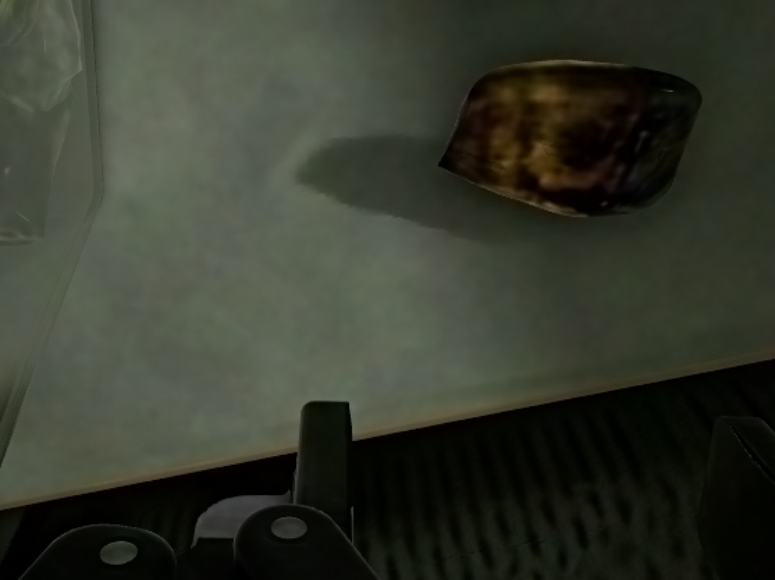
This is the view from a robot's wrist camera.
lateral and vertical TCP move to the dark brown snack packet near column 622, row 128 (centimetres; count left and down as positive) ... [-3, -3]
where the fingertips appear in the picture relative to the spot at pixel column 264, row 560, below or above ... above
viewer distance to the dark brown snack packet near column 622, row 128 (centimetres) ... 24
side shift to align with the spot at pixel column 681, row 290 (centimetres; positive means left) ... -7
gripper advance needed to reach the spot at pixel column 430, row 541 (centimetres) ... 20
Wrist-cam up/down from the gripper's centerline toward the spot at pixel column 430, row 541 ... down
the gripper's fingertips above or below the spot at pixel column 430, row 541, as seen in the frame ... above
